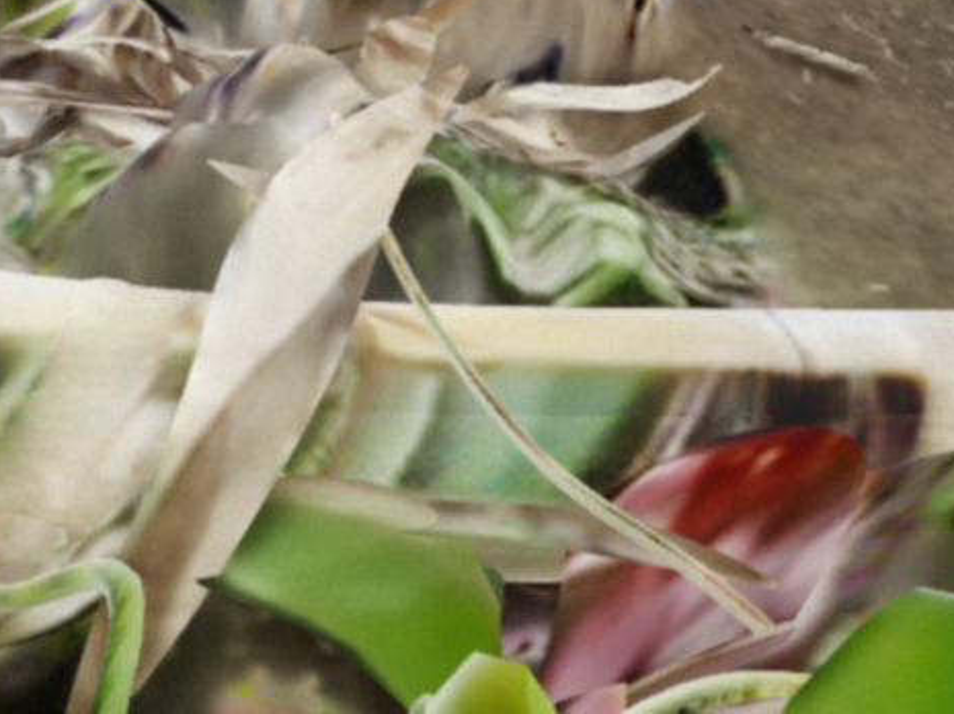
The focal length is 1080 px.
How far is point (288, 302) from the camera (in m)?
0.21
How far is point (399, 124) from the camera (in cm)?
26.1
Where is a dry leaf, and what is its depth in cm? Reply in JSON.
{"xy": [329, 232], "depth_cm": 22.8}
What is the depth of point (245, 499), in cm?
18.8
